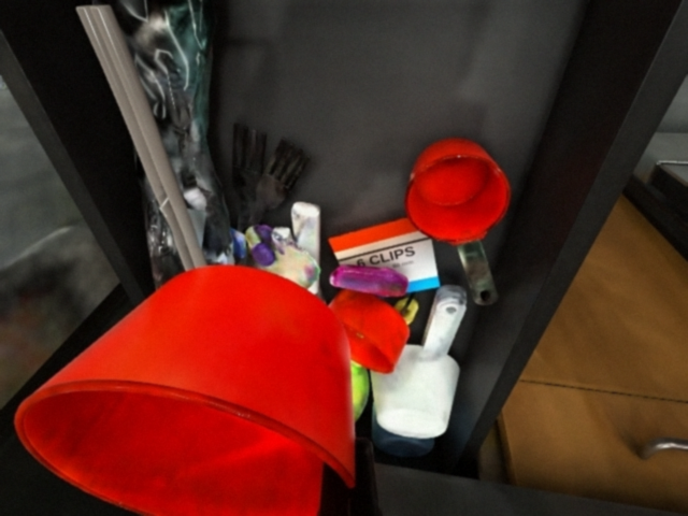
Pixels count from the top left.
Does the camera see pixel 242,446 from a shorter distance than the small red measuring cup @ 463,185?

yes

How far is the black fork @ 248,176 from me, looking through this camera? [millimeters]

Around 247mm.

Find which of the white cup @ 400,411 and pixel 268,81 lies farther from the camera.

the white cup @ 400,411

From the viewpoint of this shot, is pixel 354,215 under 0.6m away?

yes

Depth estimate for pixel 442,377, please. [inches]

Estimated at 12.0in.

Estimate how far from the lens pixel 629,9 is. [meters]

Looks like 0.132m.

